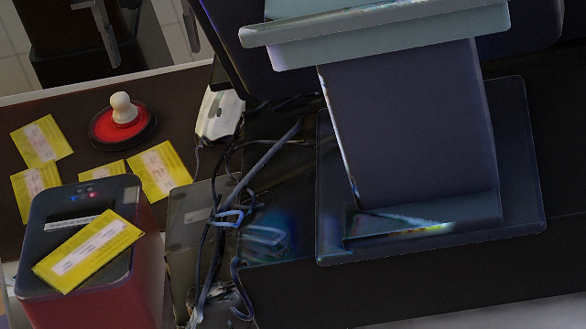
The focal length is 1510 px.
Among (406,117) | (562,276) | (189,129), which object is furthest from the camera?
(189,129)

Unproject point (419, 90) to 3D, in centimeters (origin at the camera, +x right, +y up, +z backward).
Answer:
(10.6, 6.2, -126.7)

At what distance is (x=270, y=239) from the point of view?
1.397m

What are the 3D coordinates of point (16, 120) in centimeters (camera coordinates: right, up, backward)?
(-33.1, 5.3, -181.6)

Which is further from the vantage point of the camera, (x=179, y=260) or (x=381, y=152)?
(x=179, y=260)

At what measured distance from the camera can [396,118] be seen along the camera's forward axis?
4.225 feet

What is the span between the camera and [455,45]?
1235mm

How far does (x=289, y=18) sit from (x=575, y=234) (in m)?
0.336

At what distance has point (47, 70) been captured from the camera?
84.31 inches

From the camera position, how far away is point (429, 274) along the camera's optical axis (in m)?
1.378

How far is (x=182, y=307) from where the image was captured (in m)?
1.476

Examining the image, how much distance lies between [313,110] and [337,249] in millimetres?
223

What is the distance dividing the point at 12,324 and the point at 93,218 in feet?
0.463

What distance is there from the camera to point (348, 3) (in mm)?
1231

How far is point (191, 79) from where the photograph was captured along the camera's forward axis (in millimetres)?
1794

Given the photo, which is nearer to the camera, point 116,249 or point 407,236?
point 407,236

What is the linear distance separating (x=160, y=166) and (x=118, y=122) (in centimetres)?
9.0
